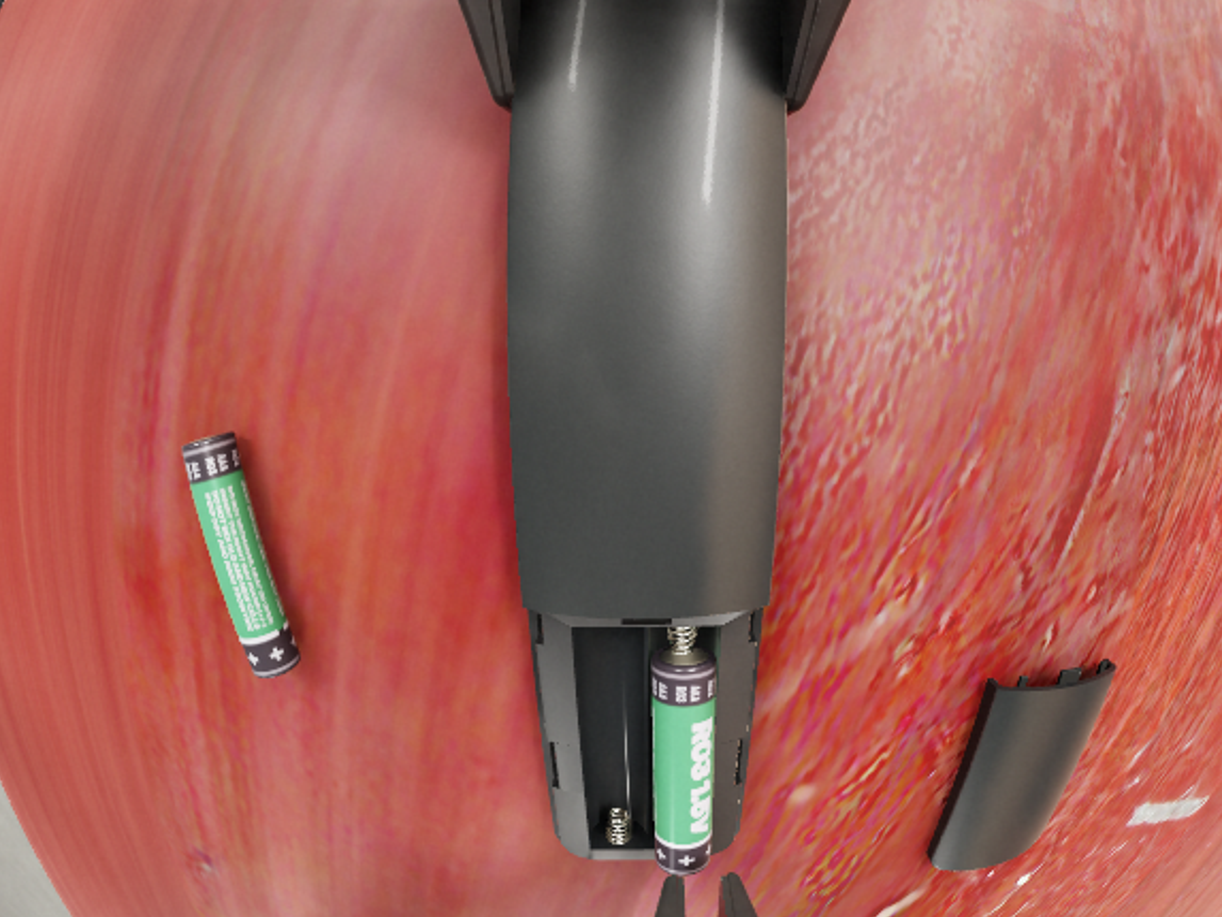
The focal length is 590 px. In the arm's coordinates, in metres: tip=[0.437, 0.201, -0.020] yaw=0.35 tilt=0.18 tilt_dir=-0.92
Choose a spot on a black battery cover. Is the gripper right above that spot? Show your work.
Black battery cover: at (1003, 794)
Spot straight below the gripper: (696, 864)
Offset right in the picture ≈ 0.070 m
Offset up in the picture ≈ -0.004 m
Picture right, in the arm's axes = (cos(yaw), sin(yaw)) = (cos(0.35), sin(0.35)) = (0.939, 0.343)
Picture up, in the arm's axes = (-sin(yaw), cos(yaw)) = (-0.343, 0.939)
Move = offset right · picture right + offset up · picture up = 0.070 · (0.939, 0.343) + (-0.004) · (-0.343, 0.939) = (0.067, 0.020) m
Target = tip + move = (0.437, 0.201) + (0.067, 0.020) = (0.504, 0.221) m
Length of the move = √(0.067² + 0.020²) = 0.070 m
Lined up (within 0.02 m)? 0.070 ≥ 0.02, so no
